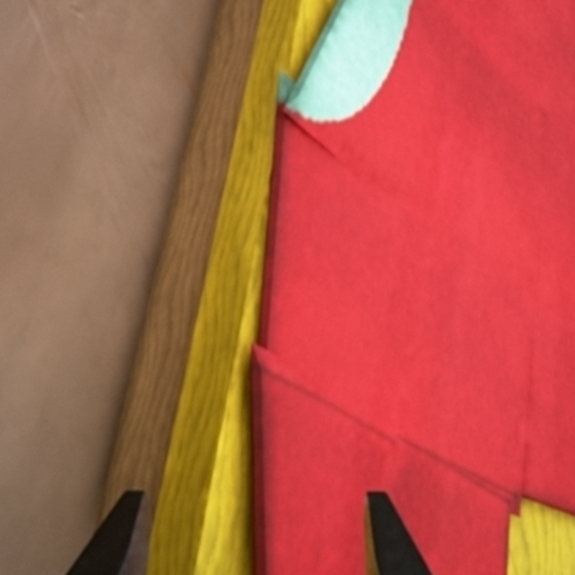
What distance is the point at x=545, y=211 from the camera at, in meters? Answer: 0.297 meters or so.
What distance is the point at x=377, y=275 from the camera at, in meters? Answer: 0.206 meters or so.
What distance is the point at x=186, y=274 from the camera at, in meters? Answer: 0.238 meters or so.
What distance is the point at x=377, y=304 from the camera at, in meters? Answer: 0.204 meters or so.
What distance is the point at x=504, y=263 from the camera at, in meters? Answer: 0.263 meters or so.
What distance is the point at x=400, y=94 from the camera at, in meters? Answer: 0.229 meters or so.
